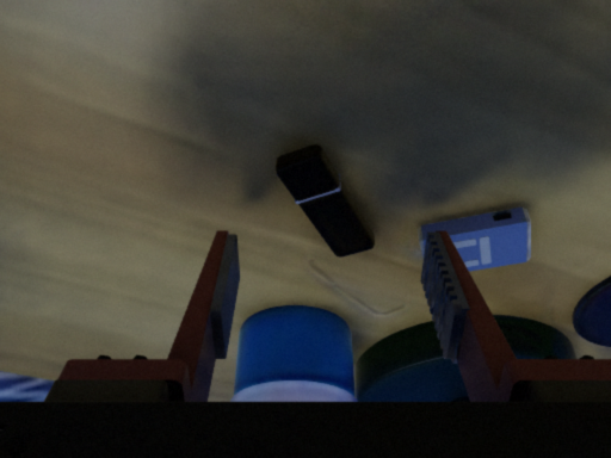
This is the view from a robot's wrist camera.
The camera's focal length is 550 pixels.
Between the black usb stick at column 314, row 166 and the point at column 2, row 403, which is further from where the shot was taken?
The black usb stick at column 314, row 166.

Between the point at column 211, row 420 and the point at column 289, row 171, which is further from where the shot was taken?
The point at column 289, row 171.

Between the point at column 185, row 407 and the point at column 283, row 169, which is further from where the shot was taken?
The point at column 283, row 169.

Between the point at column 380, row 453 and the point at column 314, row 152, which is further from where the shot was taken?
The point at column 314, row 152.

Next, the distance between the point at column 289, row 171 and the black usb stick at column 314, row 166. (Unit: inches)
0.4in.

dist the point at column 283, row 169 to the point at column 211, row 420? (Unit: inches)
4.2in.

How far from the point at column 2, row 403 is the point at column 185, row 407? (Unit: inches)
1.4in.

